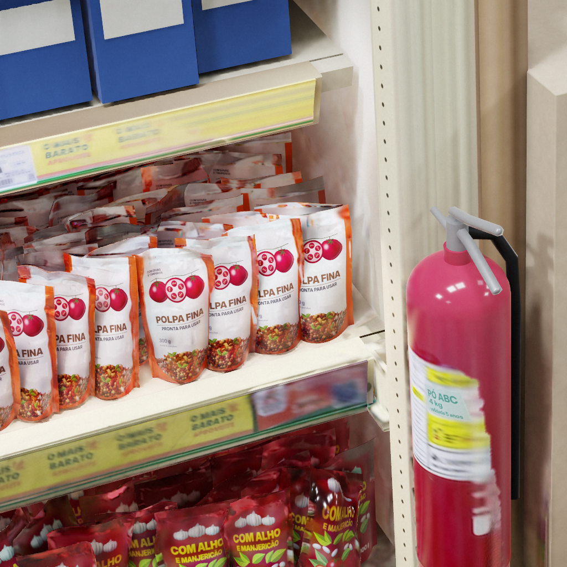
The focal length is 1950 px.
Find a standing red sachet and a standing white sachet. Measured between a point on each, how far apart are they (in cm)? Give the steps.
Standing red sachet: at (340, 498), depth: about 259.7 cm
Standing white sachet: at (177, 329), depth: about 244.6 cm
Offset in the image plane: about 30.9 cm
Depth offset = 259.7 - 244.6 = 15.1 cm
Straight-line distance = sqrt(offset in the image plane^2 + depth offset^2) = sqrt(30.9^2 + 15.1^2) = 34.4 cm
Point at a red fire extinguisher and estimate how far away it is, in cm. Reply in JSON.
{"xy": [443, 303], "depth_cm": 220.4}
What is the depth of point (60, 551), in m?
2.519
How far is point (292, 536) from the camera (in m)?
2.617
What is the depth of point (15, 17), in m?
2.268
